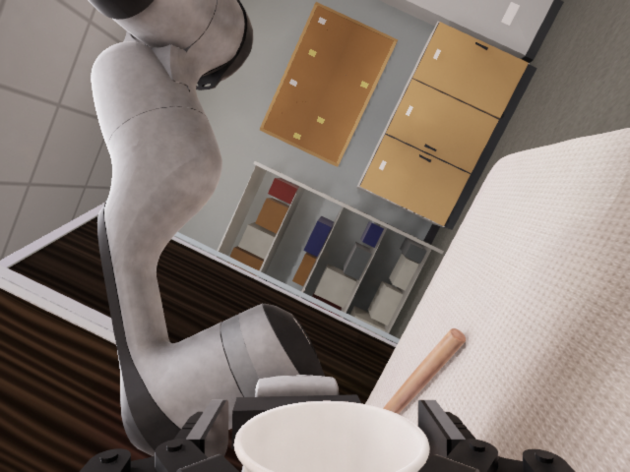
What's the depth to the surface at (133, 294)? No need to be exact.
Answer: 0.36 m
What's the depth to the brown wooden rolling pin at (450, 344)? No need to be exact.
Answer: 0.57 m
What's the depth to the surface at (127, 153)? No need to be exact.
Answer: 0.37 m
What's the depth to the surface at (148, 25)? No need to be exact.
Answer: 0.37 m
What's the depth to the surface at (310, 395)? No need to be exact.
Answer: 0.29 m
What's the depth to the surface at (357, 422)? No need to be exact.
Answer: 0.18 m
